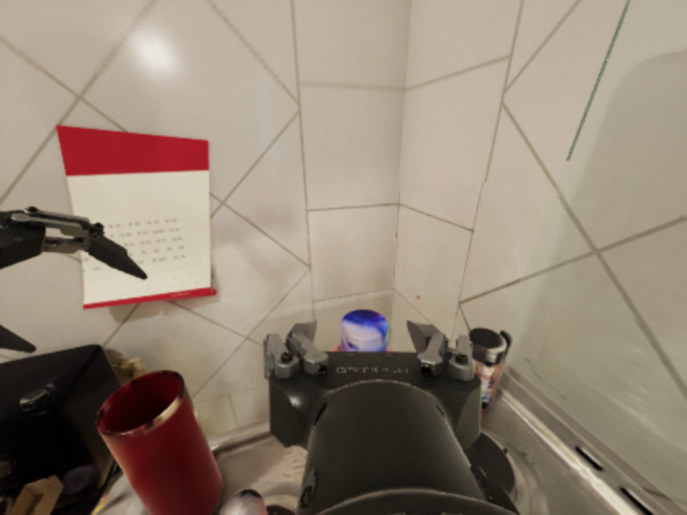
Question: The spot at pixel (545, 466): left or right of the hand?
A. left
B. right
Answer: B.

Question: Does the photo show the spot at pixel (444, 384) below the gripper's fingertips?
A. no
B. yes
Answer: B.

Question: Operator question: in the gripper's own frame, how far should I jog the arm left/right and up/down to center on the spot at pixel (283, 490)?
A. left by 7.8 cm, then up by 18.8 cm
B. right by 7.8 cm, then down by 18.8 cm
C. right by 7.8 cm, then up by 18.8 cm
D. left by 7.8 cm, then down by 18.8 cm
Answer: D.

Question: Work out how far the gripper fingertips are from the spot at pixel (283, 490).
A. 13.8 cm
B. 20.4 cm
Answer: B.

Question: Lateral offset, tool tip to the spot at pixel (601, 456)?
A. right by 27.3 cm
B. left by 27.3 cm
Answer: A.

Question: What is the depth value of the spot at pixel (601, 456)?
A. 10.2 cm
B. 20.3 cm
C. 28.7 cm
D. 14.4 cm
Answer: C.

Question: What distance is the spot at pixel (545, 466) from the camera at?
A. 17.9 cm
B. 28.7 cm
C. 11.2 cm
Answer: B.

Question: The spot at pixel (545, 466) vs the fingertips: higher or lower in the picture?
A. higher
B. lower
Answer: B.

